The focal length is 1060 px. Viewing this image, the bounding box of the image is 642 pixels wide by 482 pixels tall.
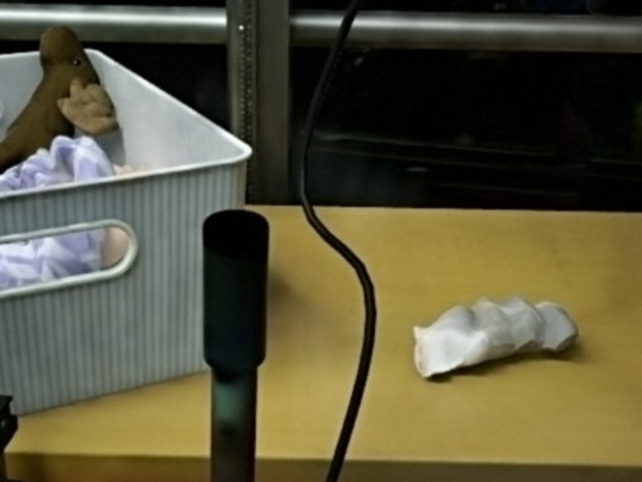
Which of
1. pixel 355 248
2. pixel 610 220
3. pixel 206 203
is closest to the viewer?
pixel 206 203

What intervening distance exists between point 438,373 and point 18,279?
0.300 m

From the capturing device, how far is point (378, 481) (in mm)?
670

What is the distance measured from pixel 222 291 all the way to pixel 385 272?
1.902 ft

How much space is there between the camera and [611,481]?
0.668 m

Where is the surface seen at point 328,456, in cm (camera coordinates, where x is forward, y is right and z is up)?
(66.7, 0.5, -13.7)

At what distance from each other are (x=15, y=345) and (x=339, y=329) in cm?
26.0

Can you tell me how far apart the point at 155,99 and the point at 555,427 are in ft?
1.359

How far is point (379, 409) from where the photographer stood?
0.721 meters

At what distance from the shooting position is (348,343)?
81.0 cm

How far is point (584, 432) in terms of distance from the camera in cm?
69.9

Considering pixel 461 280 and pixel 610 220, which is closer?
pixel 461 280

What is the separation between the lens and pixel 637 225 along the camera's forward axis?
105.3 centimetres

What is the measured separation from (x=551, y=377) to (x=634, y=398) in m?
0.059

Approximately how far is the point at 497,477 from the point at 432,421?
61 mm

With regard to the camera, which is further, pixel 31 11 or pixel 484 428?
pixel 31 11

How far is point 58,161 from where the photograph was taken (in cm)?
80.8

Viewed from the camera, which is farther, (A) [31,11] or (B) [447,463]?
(A) [31,11]

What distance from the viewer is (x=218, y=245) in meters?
0.357

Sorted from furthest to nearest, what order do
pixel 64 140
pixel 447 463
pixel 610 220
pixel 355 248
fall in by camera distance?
1. pixel 610 220
2. pixel 355 248
3. pixel 64 140
4. pixel 447 463

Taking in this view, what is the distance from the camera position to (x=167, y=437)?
684 mm

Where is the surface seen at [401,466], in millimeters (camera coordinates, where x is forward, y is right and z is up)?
(666, 51, -142)

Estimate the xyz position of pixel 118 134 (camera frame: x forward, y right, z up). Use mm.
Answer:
(968, -185, 97)
